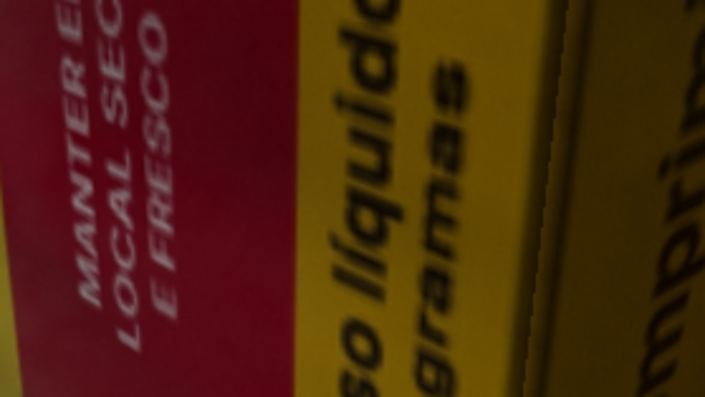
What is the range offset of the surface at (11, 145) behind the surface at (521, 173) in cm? 2.4 centimetres
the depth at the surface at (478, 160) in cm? 3.9 centimetres
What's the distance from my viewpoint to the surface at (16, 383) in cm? 6.9 centimetres
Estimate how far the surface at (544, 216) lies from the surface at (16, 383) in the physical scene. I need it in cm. 4.2 centimetres
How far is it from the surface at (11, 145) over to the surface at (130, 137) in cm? 1.1 centimetres
